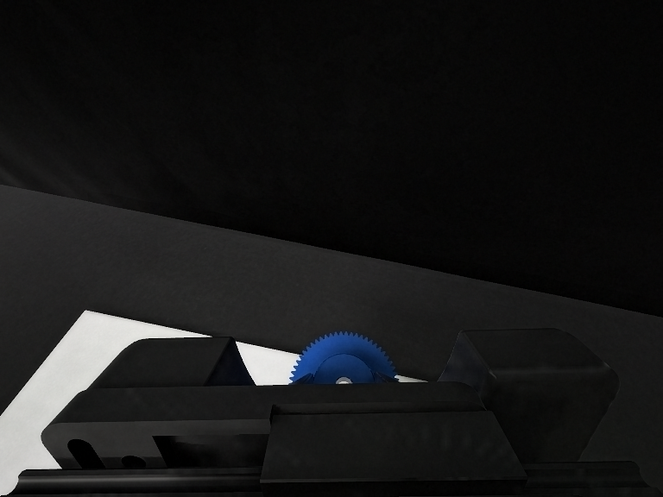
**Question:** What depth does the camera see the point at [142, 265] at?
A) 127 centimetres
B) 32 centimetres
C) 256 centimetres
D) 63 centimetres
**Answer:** B

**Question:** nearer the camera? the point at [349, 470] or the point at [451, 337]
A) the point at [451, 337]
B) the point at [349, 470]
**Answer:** B

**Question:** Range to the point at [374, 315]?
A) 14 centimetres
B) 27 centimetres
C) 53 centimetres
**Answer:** B

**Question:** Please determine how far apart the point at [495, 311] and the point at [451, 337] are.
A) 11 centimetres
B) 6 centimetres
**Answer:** B

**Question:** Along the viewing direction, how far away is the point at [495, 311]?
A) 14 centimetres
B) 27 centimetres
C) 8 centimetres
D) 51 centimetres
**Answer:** B

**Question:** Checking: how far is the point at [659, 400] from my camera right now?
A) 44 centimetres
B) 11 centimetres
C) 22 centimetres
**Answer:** C

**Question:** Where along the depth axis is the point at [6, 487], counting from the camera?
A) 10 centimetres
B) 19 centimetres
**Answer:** B

